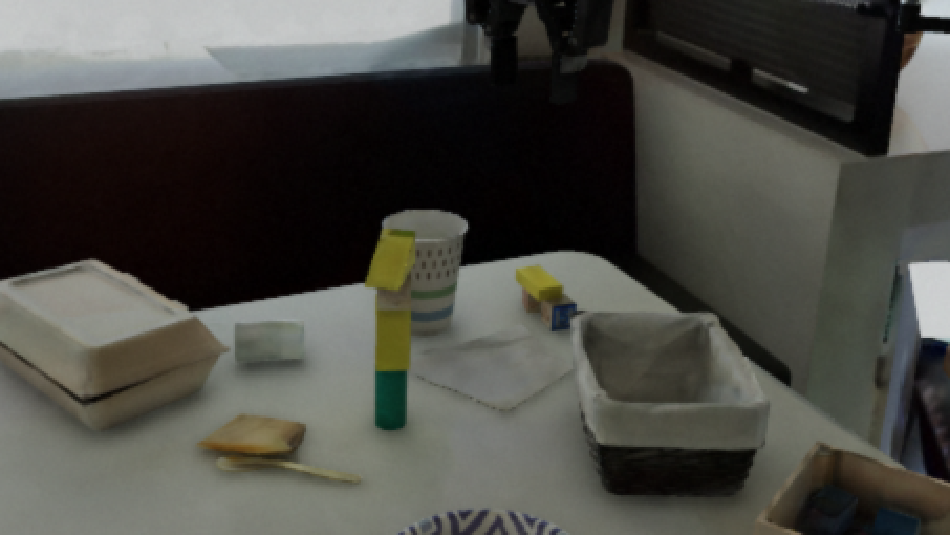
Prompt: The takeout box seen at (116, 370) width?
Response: About 5.4 inches.

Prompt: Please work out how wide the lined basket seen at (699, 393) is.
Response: About 6.3 inches.

